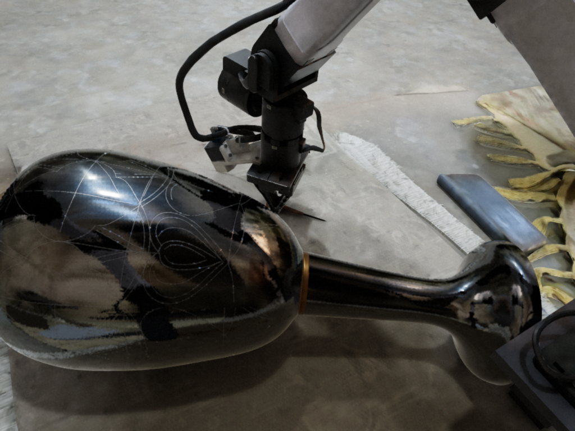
- What is the depth value of the dark black vase seen at x=145, y=296? Give it in centimetres. No need to be exact.
- 35 cm.
- If you measured straight from the spot at pixel x=289, y=7 to the spot at pixel x=30, y=296 with a ruler, what would you get? Give it in centimetres. No need to be exact.
- 36 cm.
- Please identify which of the spot at pixel x=16, y=74 and the spot at pixel x=186, y=206 is nearest the camera.
- The spot at pixel x=186, y=206.
- How much distance lies between the spot at pixel x=16, y=74 and the dark black vase seen at x=145, y=296, point to point? Give it in centimetres. No need to be exact.
- 83 cm.
- Tell me the distance from the viewpoint to the spot at pixel x=21, y=264. Give it in centimetres. No need to be exact.
- 34 cm.
- What's the straight distance from the spot at pixel x=21, y=264 over to the spot at pixel x=186, y=206? Give it in centimetres. No need to be exact.
- 14 cm.
